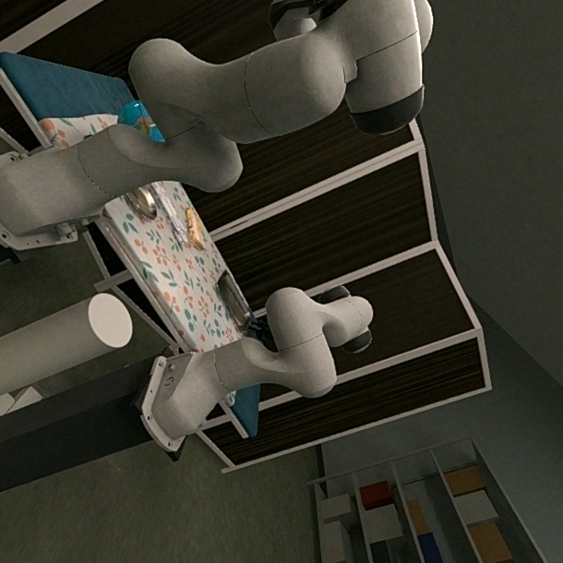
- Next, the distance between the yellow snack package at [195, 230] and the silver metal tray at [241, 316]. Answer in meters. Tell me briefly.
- roughly 0.43 m
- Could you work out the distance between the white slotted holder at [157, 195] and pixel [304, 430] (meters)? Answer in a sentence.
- I get 1.61 m.
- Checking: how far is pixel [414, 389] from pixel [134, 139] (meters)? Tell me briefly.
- 1.87 m or so.
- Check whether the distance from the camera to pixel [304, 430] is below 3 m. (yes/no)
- Yes.
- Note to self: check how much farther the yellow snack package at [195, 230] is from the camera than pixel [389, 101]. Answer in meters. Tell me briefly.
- Around 0.87 m, I think.
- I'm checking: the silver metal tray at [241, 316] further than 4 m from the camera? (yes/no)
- No.
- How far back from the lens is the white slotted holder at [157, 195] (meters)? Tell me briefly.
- 1.13 m from the camera.
